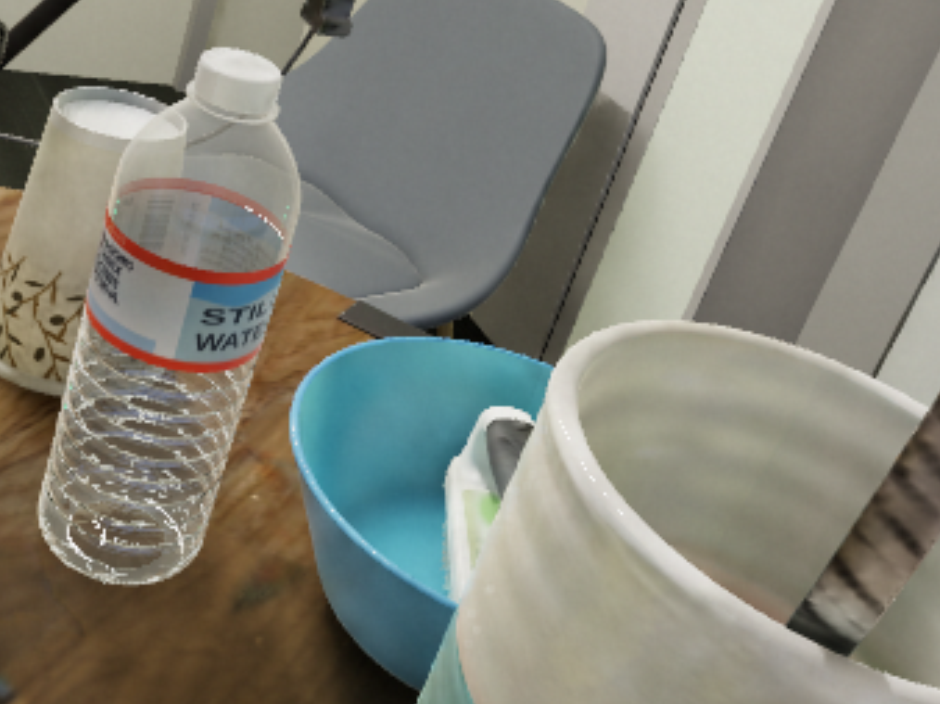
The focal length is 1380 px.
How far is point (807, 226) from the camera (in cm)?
216.2
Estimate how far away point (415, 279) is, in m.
2.36
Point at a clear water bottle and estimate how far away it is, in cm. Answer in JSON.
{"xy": [162, 407], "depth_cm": 45.9}
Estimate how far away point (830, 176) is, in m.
2.13
